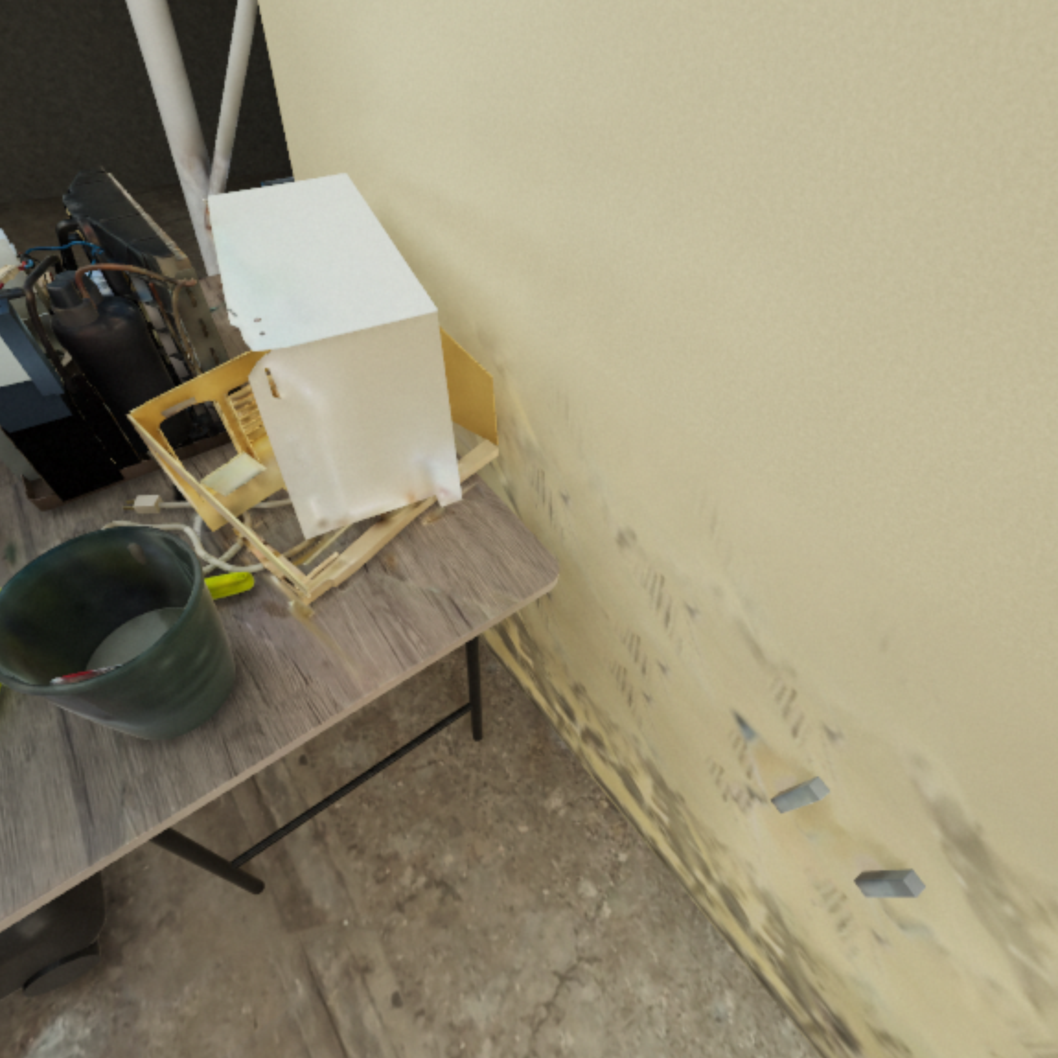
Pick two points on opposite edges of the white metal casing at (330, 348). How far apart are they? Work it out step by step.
Real span ≈ 19.9 cm
Edges: (252, 368), (438, 323)
Span in the image = √((438 − 252)² + (368 − 323)²) = 191 px
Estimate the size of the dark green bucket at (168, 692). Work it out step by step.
Real span ≈ 17.4 cm
Edges: (82, 717), (156, 528)
Span in the image = √((156 − 82)² + (717 − 528)²) = 203 px
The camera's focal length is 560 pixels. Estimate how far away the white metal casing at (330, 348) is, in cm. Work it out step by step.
Depth = focal length × real span / span in the image = 560 × 19.9 / 191 = 58.3 cm
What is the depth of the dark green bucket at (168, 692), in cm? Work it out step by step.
Depth = focal length × real span / span in the image = 560 × 17.4 / 203 = 48.0 cm
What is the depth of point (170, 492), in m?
0.794
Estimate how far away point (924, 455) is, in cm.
42.9
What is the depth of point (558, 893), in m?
1.102
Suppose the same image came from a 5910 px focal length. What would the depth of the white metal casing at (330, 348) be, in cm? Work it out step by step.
Depth = focal length × real span / span in the image = 5910 × 19.9 / 191 = 615.8 cm
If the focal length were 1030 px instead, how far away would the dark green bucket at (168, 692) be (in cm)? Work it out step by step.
Depth = focal length × real span / span in the image = 1030 × 17.4 / 203 = 88.3 cm
